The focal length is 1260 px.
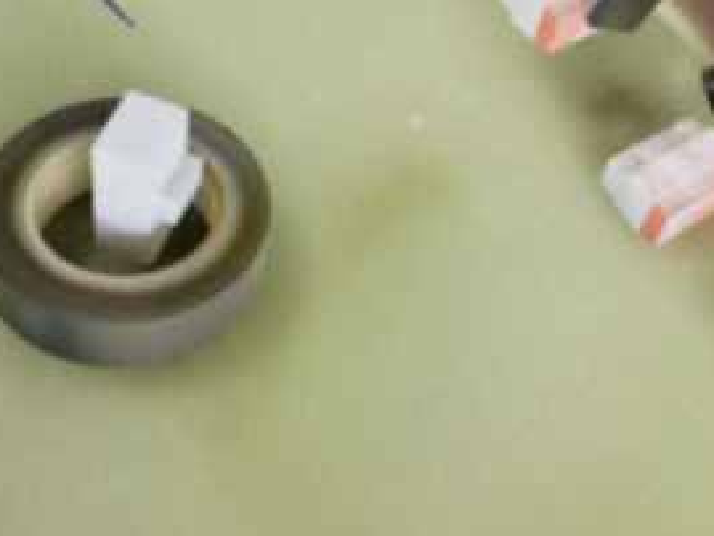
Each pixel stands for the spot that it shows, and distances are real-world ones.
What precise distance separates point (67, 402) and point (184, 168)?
0.052 metres

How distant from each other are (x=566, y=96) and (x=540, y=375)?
0.086 m

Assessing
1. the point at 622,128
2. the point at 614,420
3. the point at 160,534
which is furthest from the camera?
the point at 622,128

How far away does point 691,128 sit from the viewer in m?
0.310

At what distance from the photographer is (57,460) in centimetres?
25.5

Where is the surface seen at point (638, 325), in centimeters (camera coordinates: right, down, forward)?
(6.5, 1.3, 28.8)

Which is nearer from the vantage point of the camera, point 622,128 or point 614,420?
point 614,420

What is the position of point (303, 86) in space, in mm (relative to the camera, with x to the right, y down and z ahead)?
(-13, -46, 317)

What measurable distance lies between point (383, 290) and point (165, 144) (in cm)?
6.0

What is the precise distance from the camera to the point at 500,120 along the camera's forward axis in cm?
31.9

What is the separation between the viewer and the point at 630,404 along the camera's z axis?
27.6 centimetres

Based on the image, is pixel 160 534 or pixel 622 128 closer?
pixel 160 534

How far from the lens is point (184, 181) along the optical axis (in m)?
0.269

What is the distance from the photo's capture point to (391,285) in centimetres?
28.6

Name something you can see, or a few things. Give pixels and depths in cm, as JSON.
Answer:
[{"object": "white housing", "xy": [128, 171], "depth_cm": 25.8}, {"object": "loose housing", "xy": [548, 6], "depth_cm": 30.5}, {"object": "dark grey tape roll", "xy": [88, 309], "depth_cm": 25.5}]

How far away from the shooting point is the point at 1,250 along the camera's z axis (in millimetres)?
260

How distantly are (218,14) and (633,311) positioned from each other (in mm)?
131

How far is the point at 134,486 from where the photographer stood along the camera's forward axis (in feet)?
0.832
